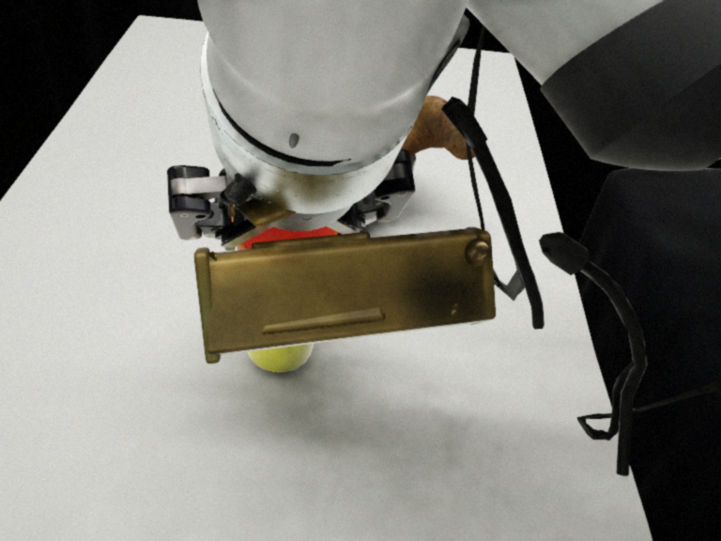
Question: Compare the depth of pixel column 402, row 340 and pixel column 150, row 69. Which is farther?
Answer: pixel column 150, row 69

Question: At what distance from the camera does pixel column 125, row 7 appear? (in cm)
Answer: 122.2 centimetres

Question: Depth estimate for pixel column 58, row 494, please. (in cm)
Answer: 43.2 centimetres

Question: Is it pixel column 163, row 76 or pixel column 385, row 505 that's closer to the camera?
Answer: pixel column 385, row 505

